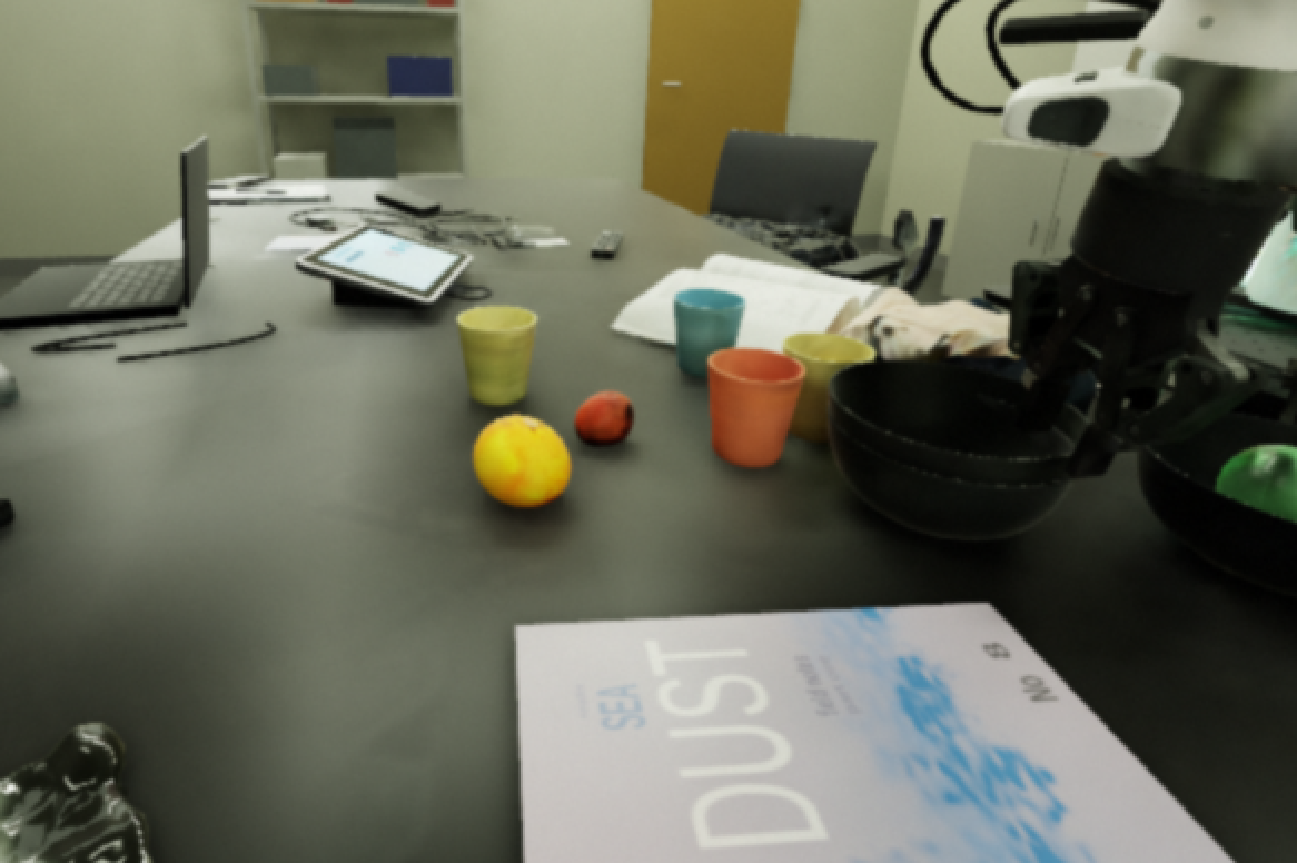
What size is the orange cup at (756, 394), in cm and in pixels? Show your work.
Actual span ≈ 10.3 cm
Endpoints: (756, 349), (756, 467)
Span in pixels = 467 - 349 = 118 px
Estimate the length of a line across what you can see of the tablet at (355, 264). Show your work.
Actual span ≈ 25.1 cm
Endpoints: (296, 262), (464, 270)
Span in pixels = √((464 - 296)² + (270 - 262)²) = 168 px
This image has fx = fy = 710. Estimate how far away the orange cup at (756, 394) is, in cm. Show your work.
Distance from the camera = focal length × actual span / span in pixels = 710 × 10.3 / 118 = 62.0 cm
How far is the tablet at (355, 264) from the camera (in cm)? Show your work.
Distance from the camera = focal length × actual span / span in pixels = 710 × 25.1 / 168 = 106.1 cm
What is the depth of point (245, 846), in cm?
29.4
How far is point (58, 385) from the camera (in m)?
0.729
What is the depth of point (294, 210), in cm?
172.3
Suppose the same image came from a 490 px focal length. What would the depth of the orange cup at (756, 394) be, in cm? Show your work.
Distance from the camera = focal length × actual span / span in pixels = 490 × 10.3 / 118 = 42.8 cm
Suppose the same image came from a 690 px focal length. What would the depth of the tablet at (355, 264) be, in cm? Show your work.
Distance from the camera = focal length × actual span / span in pixels = 690 × 25.1 / 168 = 103.1 cm
